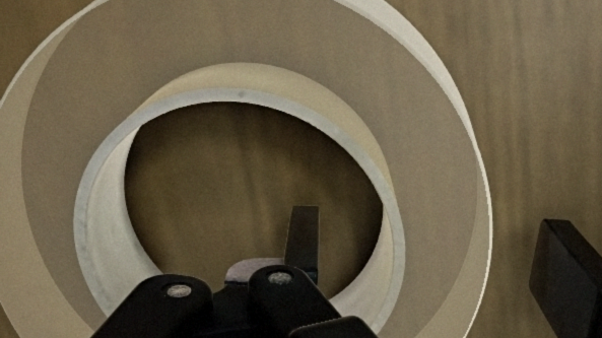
How far does the surface at [260, 119] lie from the point of view of this shot (cm)? 17.1 centimeters
How far does the surface at [598, 120] lie from the point of view of this shot (cm)? 17.0 centimeters
Q: lateral offset of the surface at [598, 120] from the end effector's fingertips. I need it in cm. Right: 4.7 centimeters
